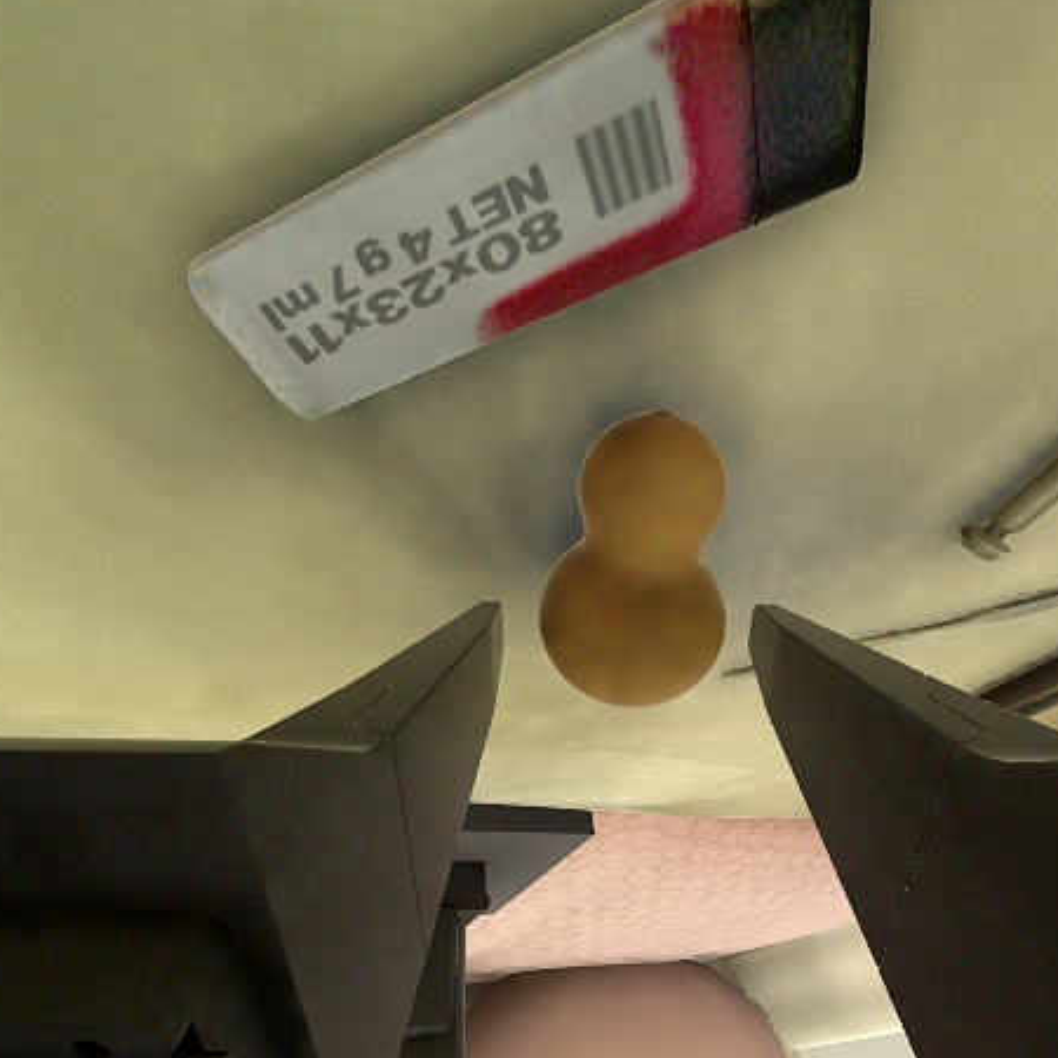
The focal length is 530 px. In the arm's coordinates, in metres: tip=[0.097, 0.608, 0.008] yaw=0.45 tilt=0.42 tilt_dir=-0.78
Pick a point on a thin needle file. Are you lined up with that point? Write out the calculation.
Thin needle file: pixel (1033, 605)
Spot straight below the gripper: (615, 584)
Offset right in the image ≈ 0.117 m
Offset up in the image ≈ -0.025 m
Image right, in the arm's axes = (cos(yaw), sin(yaw)) = (cos(0.45), sin(0.45)) = (0.900, 0.435)
Image up, in the arm's axes = (-sin(yaw), cos(yaw)) = (-0.435, 0.900)
Move = offset right × image right + offset up × image up = 0.117 × (0.900, 0.435) + (-0.025) × (-0.435, 0.900) = (0.116, 0.028) m
New position = tip + move = (0.097, 0.608) + (0.116, 0.028) = (0.213, 0.636) m
Distance to move = √(0.116² + 0.028²) = 0.119 m
Lined up (within 0.02 m)? 0.119 ≥ 0.02, so no
